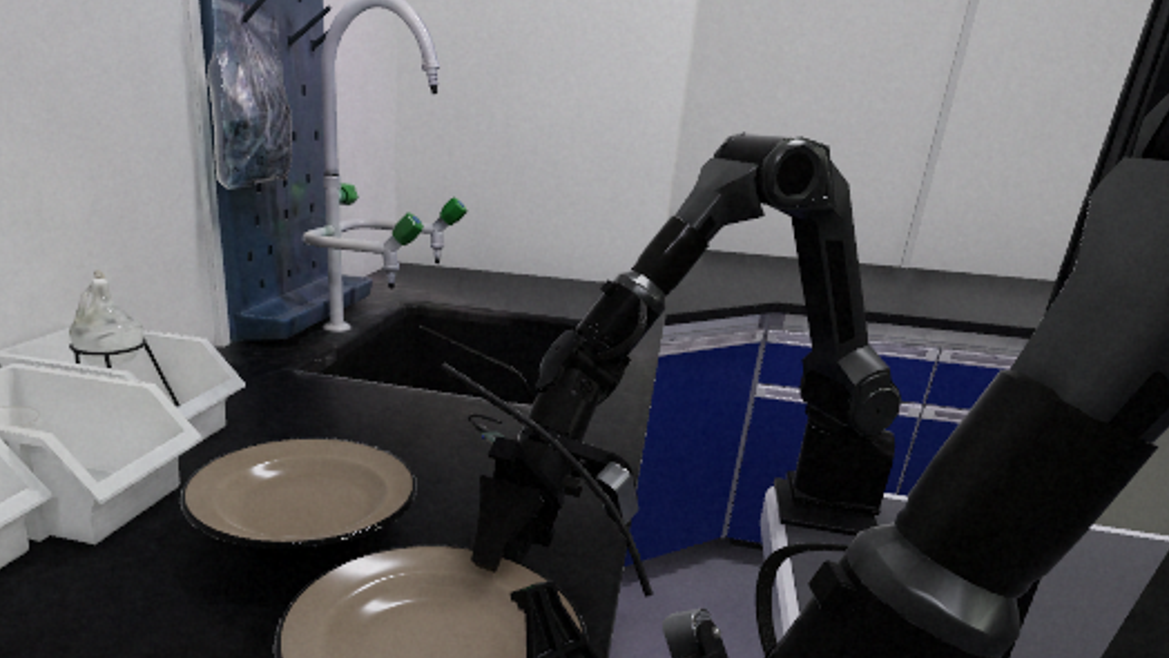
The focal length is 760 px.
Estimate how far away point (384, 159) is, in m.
1.955
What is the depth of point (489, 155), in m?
1.964
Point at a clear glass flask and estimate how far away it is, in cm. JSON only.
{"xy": [117, 335], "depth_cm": 90.3}
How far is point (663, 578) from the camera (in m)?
2.141
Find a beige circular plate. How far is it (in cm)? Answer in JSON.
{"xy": [329, 496], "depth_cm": 79.8}
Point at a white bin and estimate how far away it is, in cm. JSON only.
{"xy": [99, 420], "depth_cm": 85.3}
